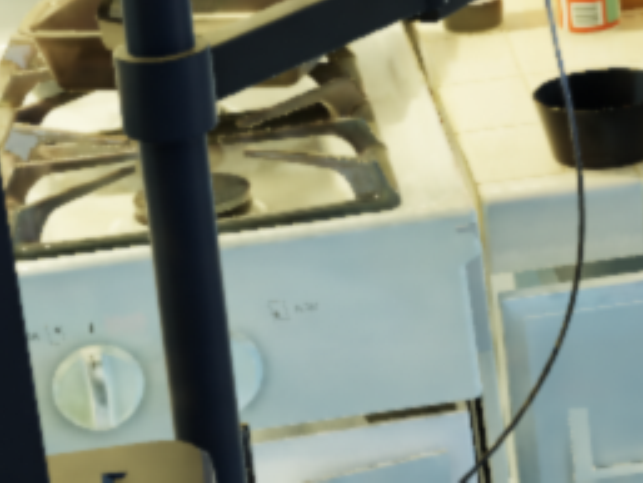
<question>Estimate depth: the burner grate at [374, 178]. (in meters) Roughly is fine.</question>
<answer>2.6</answer>
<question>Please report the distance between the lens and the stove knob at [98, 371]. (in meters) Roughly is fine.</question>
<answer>2.5</answer>
